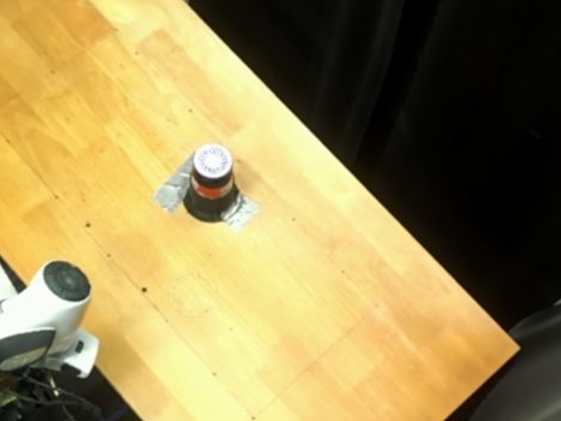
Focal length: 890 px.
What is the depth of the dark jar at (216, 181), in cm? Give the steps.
Real size ≈ 7.1 cm
Endpoints: (191, 180), (231, 182)
Size in pixels = √((231 − 191)² + (182 − 180)²) = 40 px
Depth = focal length × real size / size in pixels = 890 × 7.1 / 40 = 158.0 cm
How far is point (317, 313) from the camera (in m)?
1.584
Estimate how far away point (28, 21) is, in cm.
170.1
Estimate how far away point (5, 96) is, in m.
1.647
